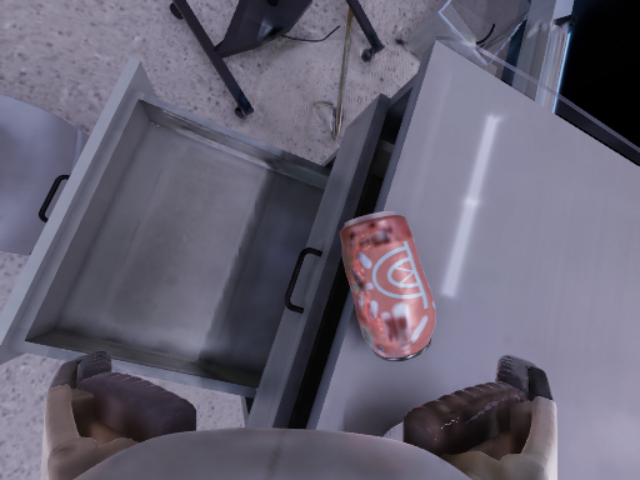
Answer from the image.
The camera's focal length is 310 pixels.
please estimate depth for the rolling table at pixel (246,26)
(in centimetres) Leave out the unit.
107.4
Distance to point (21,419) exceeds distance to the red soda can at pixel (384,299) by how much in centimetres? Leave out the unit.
64.9
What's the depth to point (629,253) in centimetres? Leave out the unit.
44.0
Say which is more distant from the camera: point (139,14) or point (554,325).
point (139,14)
